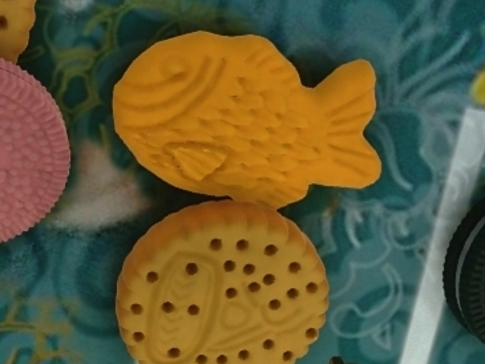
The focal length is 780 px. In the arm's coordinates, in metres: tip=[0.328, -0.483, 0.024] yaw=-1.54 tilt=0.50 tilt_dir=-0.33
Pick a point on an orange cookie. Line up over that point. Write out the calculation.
Orange cookie: at (251, 274)
Spot straight below the gripper: (133, 289)
Error right in the picture ≈ 0.025 m
Error up in the picture ≈ 0.002 m
Picture right, in the arm's axes = (cos(yaw), sin(yaw)) = (cos(-1.54), sin(-1.54)) = (0.031, -1.000)
Picture up, in the arm's axes = (-sin(yaw), cos(yaw)) = (1.000, 0.031)
Move = error right × picture right + error up × picture up = 0.025 × (0.031, -1.000) + 0.002 × (1.000, 0.031) = (0.003, -0.025) m
Target = tip + move = (0.328, -0.483) + (0.003, -0.025) = (0.331, -0.508) m
Length of the move = √(0.003² + (-0.025)²) = 0.025 m
Lined up already (within 0.02 m)? 0.025 ≥ 0.02, so no
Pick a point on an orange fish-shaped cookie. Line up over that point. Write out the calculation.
Orange fish-shaped cookie: at (197, 91)
Spot straight below the gripper: (133, 289)
Error right in the picture ≈ 0.014 m
Error up in the picture ≈ 0.042 m
Picture right, in the arm's axes = (cos(yaw), sin(yaw)) = (cos(-1.54), sin(-1.54)) = (0.031, -1.000)
Picture up, in the arm's axes = (-sin(yaw), cos(yaw)) = (1.000, 0.031)
Move = error right × picture right + error up × picture up = 0.014 × (0.031, -1.000) + 0.042 × (1.000, 0.031) = (0.042, -0.013) m
Target = tip + move = (0.328, -0.483) + (0.042, -0.013) = (0.370, -0.496) m
Length of the move = √(0.042² + (-0.013)²) = 0.044 m
Lined up already (within 0.02 m)? 0.044 ≥ 0.02, so no
